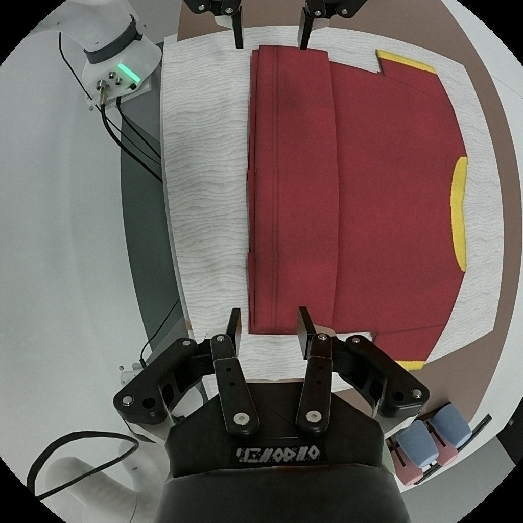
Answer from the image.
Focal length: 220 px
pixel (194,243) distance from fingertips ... 0.097 m.
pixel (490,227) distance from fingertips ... 0.330 m.
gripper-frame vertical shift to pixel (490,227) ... Up: 0.079 m.
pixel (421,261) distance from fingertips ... 0.174 m.
